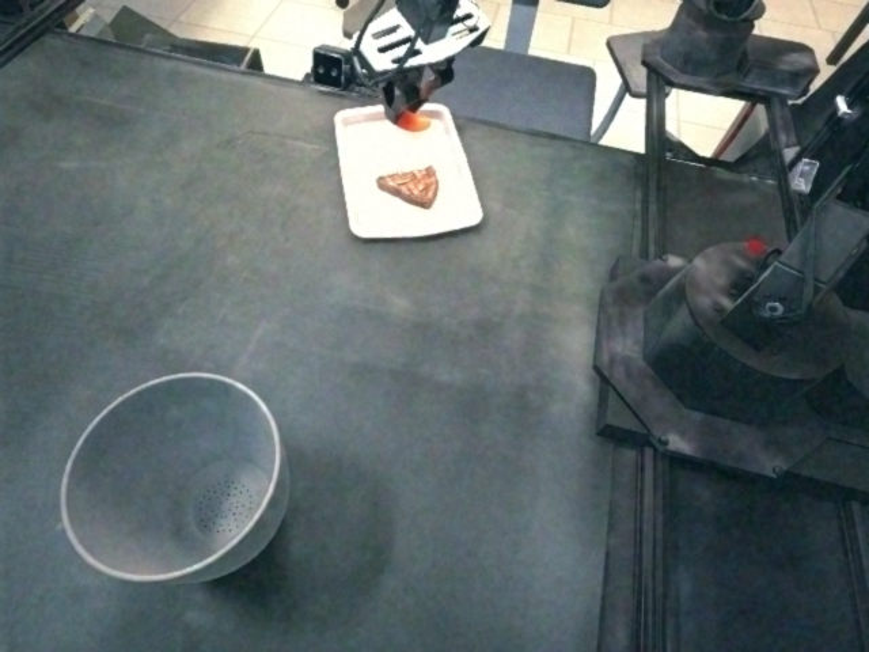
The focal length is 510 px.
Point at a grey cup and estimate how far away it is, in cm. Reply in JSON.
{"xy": [151, 508], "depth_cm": 36.9}
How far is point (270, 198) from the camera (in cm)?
57.0
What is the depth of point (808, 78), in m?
0.685
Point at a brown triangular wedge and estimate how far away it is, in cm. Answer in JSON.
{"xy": [409, 185], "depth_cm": 56.9}
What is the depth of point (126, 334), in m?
0.469
